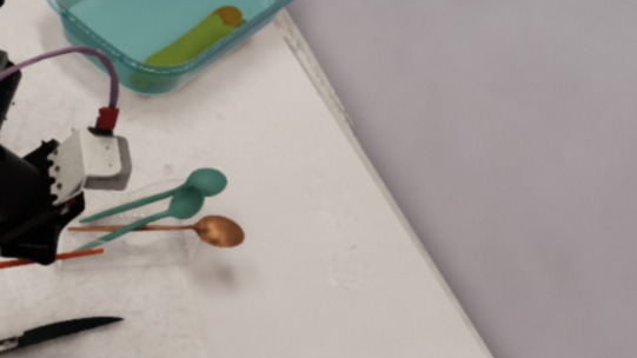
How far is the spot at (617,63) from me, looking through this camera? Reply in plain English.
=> Its depth is about 95.8cm.
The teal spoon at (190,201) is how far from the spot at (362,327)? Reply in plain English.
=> I get 25.0cm.
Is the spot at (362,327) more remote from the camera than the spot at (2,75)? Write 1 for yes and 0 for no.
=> 1
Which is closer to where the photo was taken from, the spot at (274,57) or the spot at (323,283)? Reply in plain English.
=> Going with the spot at (323,283).
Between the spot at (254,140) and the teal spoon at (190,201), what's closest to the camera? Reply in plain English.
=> The teal spoon at (190,201) is closer.
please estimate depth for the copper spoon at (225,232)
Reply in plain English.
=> The camera is 111.1cm from the copper spoon at (225,232).
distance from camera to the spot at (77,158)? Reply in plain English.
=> The camera is 85.2cm from the spot at (77,158).
